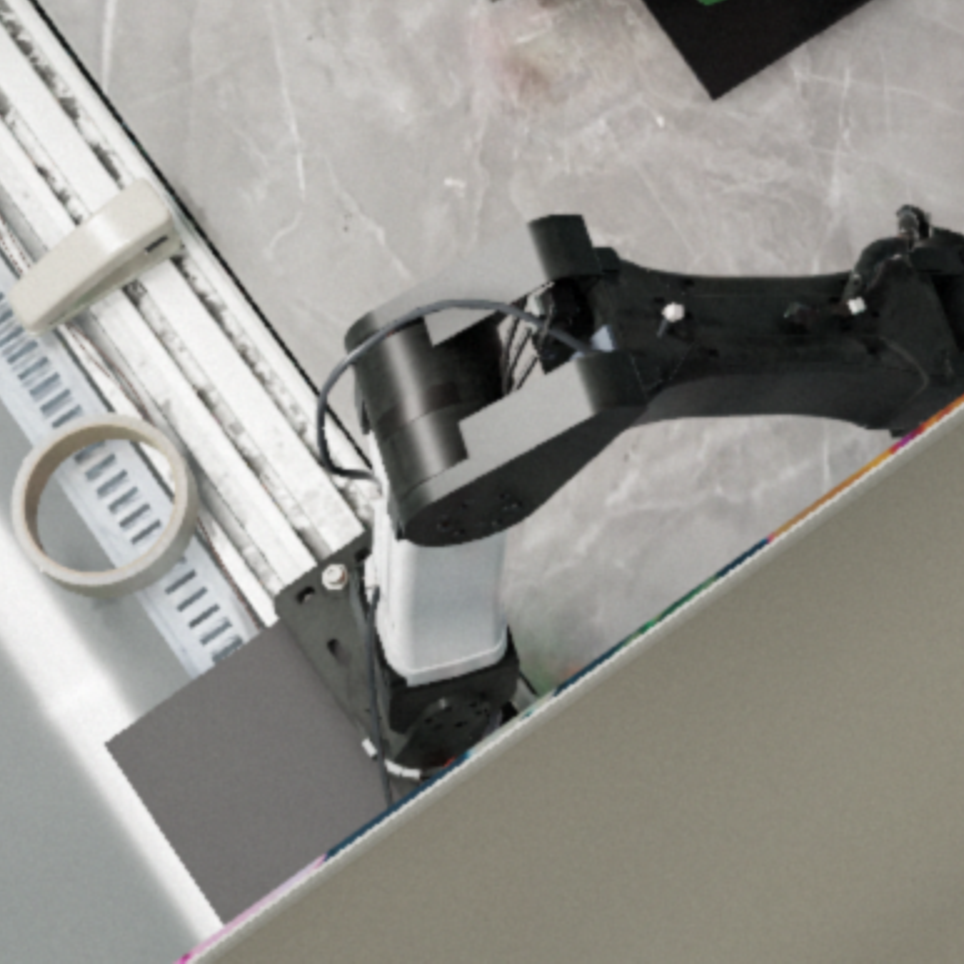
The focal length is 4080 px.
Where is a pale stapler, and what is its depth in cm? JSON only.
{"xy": [91, 258], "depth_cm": 213.1}
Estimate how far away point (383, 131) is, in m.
2.187
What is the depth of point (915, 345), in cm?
176.5
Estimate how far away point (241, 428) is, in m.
2.142
